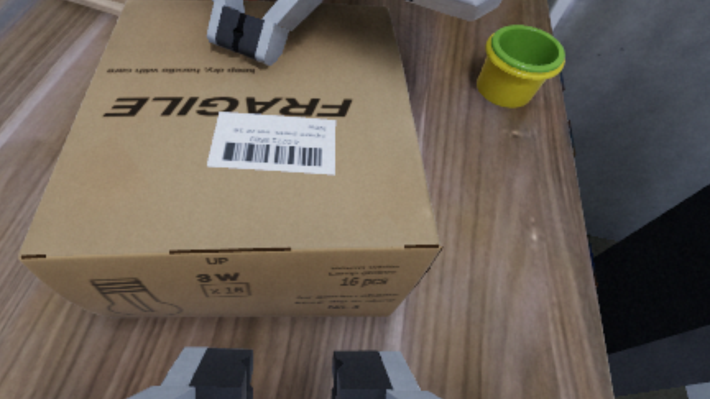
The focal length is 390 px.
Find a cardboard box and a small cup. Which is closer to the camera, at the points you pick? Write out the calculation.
Cardboard box: at (181, 122), depth ≈ 16.7 cm
Small cup: at (539, 46), depth ≈ 29.4 cm
Comparison: 16.7 < 29.4
Closer to the camera: cardboard box
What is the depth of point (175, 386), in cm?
6.9
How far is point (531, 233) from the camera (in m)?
0.244
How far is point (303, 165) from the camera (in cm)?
15.7
